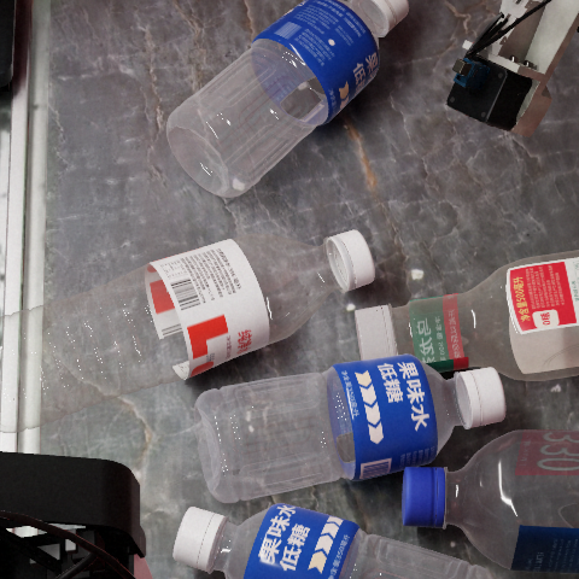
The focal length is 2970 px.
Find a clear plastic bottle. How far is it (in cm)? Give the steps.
Location: (332, 62)
Edges: (187, 173), (376, 3)
Size in the image = sqrt((376 - 187)^2 + (173 - 3)^2) = 254 px
Actual size ≈ 14.8 cm
Distance from the camera = focal length * actual size / size in the image = 2970 * 14.8 / 254 = 173.1 cm
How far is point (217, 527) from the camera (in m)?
1.52
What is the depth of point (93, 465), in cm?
112.1
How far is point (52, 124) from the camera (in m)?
1.71
